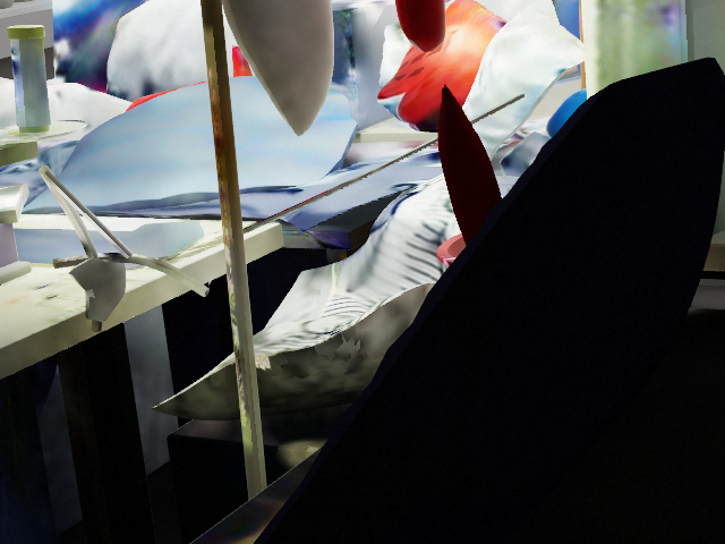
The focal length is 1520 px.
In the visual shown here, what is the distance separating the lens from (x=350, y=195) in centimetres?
246.1

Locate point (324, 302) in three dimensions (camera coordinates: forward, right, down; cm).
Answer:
(238.5, -6.0, 4.7)

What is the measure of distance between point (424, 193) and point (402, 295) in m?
0.452

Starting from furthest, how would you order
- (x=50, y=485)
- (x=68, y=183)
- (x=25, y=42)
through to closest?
(x=50, y=485)
(x=68, y=183)
(x=25, y=42)

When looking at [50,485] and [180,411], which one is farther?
[50,485]

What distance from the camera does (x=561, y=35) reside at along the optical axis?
8.263ft

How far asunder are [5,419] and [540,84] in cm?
117.2

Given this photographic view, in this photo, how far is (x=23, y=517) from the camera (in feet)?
9.476

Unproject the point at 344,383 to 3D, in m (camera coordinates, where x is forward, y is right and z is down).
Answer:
(2.106, -0.024, 0.155)

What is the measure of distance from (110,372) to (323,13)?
833mm

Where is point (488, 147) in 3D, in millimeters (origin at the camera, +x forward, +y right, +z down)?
(2617, 218, -214)

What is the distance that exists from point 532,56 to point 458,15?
1.104 ft

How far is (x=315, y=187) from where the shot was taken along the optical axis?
253.2 cm

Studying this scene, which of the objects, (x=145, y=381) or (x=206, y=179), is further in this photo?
(x=145, y=381)

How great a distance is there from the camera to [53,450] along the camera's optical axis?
10.605 ft

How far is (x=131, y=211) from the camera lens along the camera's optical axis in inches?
104.39

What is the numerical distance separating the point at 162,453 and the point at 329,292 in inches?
51.86

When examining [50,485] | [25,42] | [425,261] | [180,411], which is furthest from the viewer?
[50,485]

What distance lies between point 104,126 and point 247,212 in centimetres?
54.4

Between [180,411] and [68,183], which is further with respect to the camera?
[68,183]

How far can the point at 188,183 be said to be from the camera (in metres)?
2.637

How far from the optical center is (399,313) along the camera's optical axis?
200.9cm

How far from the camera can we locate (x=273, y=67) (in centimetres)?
196.0
